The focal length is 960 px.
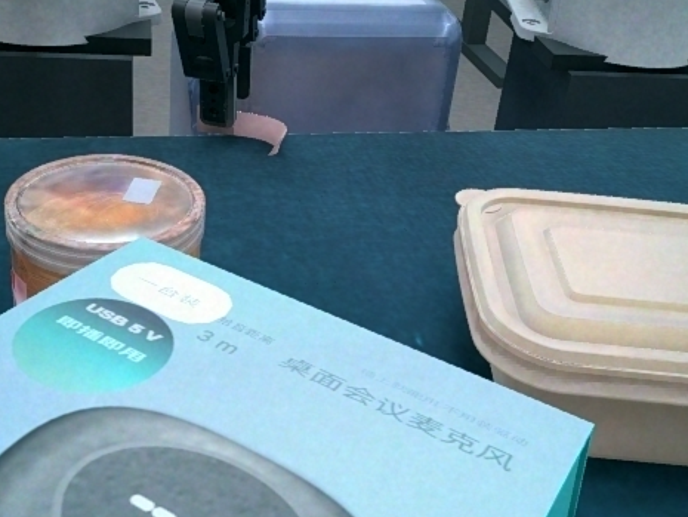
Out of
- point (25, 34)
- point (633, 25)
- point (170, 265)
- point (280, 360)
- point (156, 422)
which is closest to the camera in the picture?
point (156, 422)

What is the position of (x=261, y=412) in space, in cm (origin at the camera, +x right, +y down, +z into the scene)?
(-2.2, 4.1, 25.9)

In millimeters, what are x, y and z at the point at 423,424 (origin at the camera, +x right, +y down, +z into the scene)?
(22, 45, 263)

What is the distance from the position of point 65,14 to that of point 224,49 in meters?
0.235

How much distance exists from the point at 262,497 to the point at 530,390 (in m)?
0.171

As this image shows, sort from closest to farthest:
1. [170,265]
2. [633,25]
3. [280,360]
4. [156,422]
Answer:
[156,422] → [280,360] → [170,265] → [633,25]

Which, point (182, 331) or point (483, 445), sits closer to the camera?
point (483, 445)

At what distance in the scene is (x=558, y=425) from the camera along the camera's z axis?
26.9 cm

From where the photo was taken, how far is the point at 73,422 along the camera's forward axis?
9.75 inches

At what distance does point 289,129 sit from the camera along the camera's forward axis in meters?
0.818

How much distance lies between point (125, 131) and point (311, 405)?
0.540 metres

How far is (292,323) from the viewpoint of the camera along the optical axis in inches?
11.68

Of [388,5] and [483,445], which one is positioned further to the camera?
[388,5]

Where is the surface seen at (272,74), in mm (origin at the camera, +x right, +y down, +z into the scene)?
(-58, -151, 786)

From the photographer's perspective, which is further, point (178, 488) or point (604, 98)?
point (604, 98)

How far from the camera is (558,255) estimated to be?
40.2cm

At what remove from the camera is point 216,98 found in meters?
0.577

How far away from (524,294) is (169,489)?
19.2 centimetres

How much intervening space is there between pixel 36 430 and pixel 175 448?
1.41 inches

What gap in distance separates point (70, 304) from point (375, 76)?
0.558 m

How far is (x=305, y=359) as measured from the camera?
0.282 metres

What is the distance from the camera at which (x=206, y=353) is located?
0.278m

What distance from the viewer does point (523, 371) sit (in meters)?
0.359
